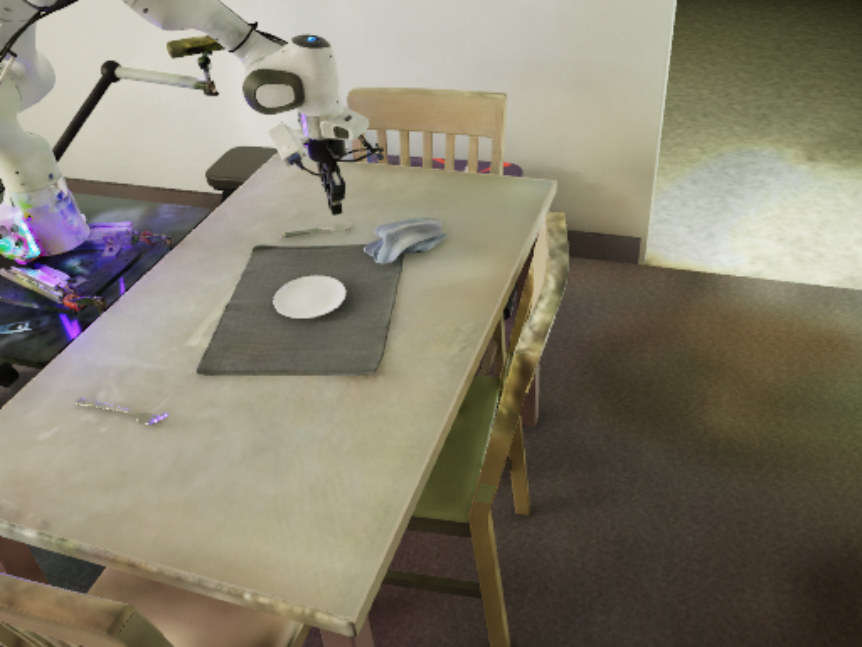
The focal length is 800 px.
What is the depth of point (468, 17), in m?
2.598
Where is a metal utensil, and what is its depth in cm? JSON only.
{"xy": [81, 401], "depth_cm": 137.8}
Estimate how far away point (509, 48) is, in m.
2.616
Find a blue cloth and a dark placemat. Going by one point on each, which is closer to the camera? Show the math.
Blue cloth: pixel (425, 235), depth ≈ 170.3 cm
Dark placemat: pixel (250, 332), depth ≈ 150.5 cm
Comparison: 150.5 < 170.3
Answer: dark placemat
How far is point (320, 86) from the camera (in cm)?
146.6
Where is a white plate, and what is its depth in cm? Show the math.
Pixel: (315, 292)
Edge pixels: (274, 297), (345, 297)
Apparent span = 345 - 274 = 71 px
Real span ≈ 14.0 cm
Distance from the camera = focal length · real span / apparent span = 800 · 14.0 / 71 = 157.7 cm
